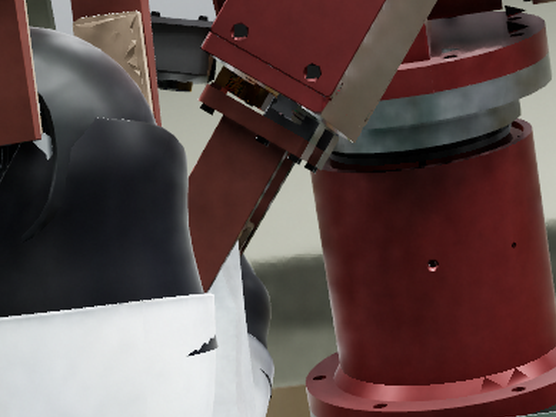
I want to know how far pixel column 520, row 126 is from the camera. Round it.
122 cm
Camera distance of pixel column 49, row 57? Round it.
76 cm
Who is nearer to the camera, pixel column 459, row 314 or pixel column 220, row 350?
pixel column 220, row 350
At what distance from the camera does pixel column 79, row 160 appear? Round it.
75 cm
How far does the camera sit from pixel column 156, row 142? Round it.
77 cm
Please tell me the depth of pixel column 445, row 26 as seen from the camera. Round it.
122 cm
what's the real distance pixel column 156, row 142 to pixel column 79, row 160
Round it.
3 cm
